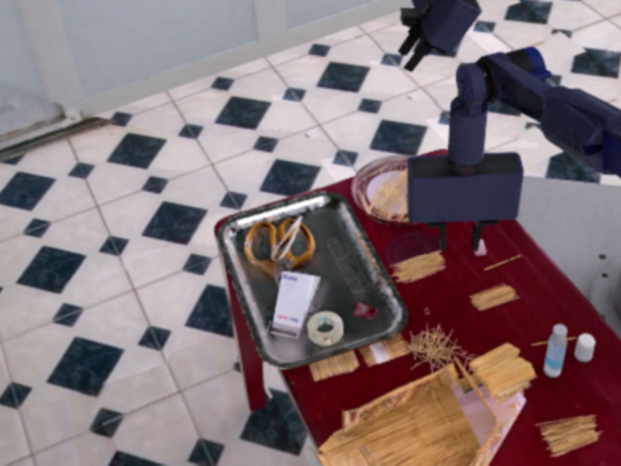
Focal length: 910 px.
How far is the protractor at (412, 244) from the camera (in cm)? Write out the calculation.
True size ≈ 8.5 cm
Edges: (385, 253), (437, 236)
Size in the image = √((437 - 385)² + (253 - 236)²) = 55 px
Depth = focal length × true size / size in the image = 910 × 8.5 / 55 = 140.6 cm
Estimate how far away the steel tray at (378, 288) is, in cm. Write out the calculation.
True size ≈ 21.5 cm
Edges: (240, 303), (376, 253)
Size in the image = √((376 - 240)² + (303 - 253)²) = 145 px
Depth = focal length × true size / size in the image = 910 × 21.5 / 145 = 134.9 cm
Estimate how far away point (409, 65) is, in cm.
150.2
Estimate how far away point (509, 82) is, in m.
1.081
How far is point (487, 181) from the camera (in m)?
1.199
